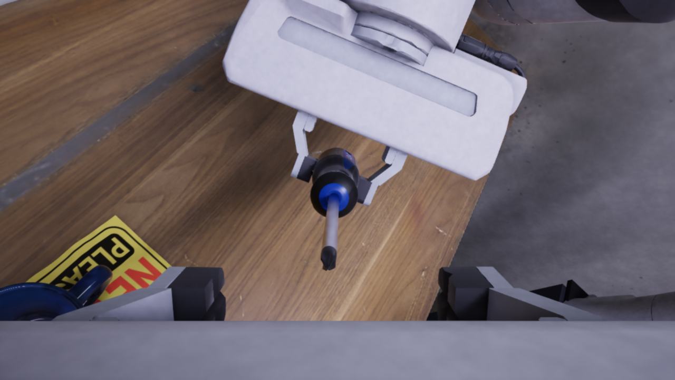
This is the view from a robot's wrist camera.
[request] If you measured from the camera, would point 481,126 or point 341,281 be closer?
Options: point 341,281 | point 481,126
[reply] point 481,126
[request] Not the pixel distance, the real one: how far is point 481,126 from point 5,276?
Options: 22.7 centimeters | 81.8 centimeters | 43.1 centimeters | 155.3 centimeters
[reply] 43.1 centimeters
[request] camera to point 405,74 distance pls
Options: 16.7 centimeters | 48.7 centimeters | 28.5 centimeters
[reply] 28.5 centimeters
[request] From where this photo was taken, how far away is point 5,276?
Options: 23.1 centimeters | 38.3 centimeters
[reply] 38.3 centimeters
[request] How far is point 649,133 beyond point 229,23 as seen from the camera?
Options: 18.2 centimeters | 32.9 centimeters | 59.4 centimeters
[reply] 32.9 centimeters
